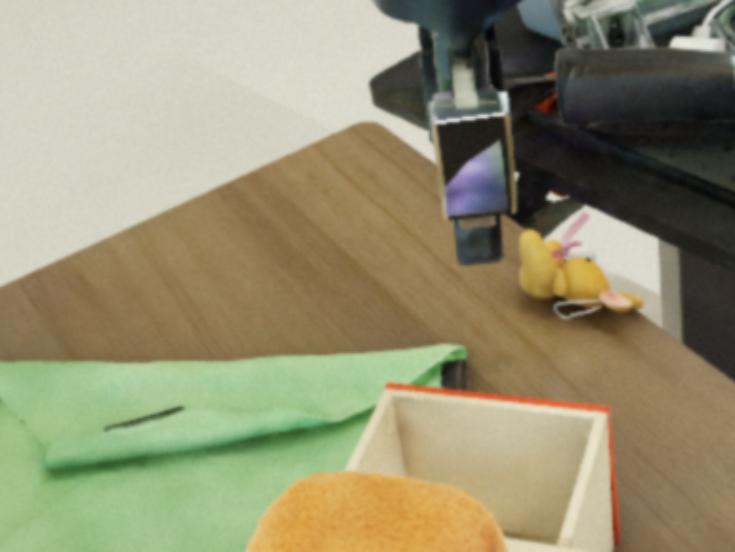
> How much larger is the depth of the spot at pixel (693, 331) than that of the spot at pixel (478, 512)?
The spot at pixel (693, 331) is 541 mm farther back.
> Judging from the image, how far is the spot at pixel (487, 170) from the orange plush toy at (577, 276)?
My estimate is 276 mm.
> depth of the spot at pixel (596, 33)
I'd estimate 991 mm.
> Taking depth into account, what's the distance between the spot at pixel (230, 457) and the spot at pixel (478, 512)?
Approximately 310 mm.
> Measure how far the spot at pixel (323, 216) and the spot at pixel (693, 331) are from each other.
It comes to 308 mm.
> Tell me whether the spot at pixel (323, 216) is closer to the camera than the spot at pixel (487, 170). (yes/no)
No.
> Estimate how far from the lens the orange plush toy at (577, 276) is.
Around 814 mm.
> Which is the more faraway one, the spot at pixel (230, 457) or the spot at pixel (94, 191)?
the spot at pixel (94, 191)
